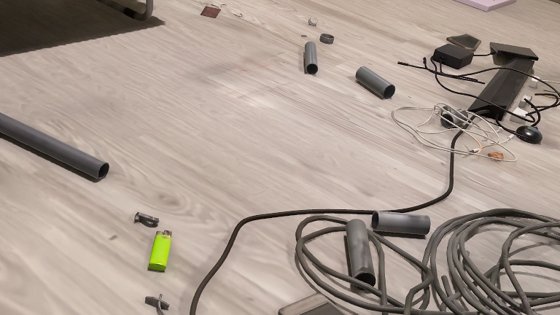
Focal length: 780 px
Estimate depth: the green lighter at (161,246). 99.9 centimetres
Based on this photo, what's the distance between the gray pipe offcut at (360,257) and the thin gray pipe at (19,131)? 54.0 centimetres
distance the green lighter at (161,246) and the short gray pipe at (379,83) 78.9 centimetres
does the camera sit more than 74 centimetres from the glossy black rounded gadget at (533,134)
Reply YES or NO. YES
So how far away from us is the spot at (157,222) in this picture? 105.4 centimetres
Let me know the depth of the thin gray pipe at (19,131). 116.1 centimetres
